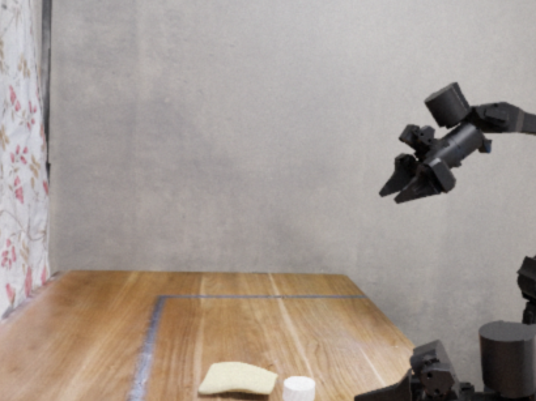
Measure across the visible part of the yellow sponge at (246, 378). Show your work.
Actual span: about 10.3 cm
Edge pixels: (205, 378), (276, 378)
Span in the image = 276 - 205 = 71 px
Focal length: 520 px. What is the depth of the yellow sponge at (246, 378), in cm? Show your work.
Depth = focal length * actual span / span in the image = 520 * 10.3 / 71 = 75.4 cm
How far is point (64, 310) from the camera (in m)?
1.018
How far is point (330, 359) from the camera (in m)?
0.880
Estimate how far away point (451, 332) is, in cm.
160.4
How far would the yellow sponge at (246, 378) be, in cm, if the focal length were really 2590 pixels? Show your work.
Depth = focal length * actual span / span in the image = 2590 * 10.3 / 71 = 375.7 cm
